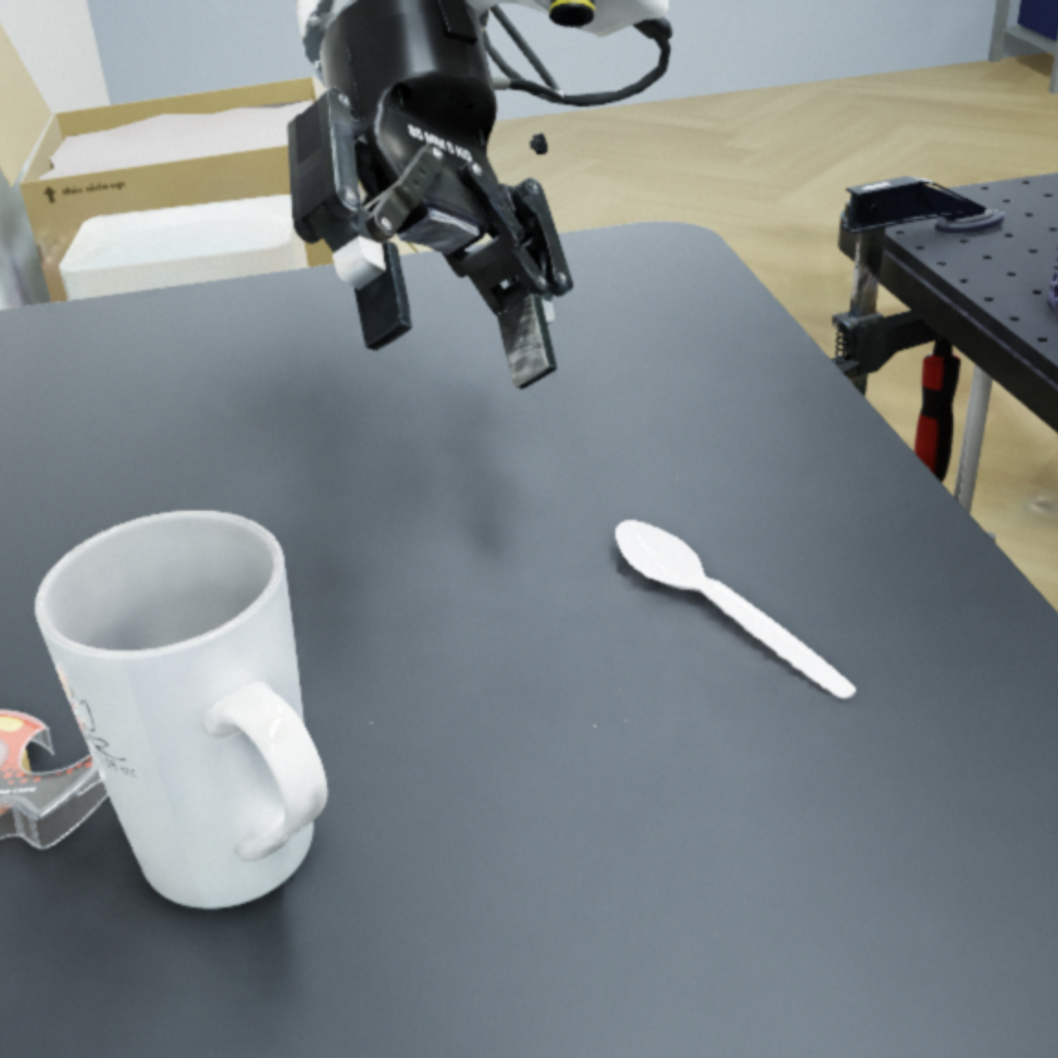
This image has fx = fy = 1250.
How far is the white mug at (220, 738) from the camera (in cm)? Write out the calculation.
Actual size ≈ 14.5 cm
Opposite edges: (133, 520), (279, 885)
Apparent size = sqrt((279 - 133)^2 + (885 - 520)^2) = 393 px
Depth = focal length * actual size / apparent size = 1250 * 14.5 / 393 = 46.1 cm
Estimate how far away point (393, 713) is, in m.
0.546
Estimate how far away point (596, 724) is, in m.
0.525
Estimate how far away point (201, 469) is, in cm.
75.0
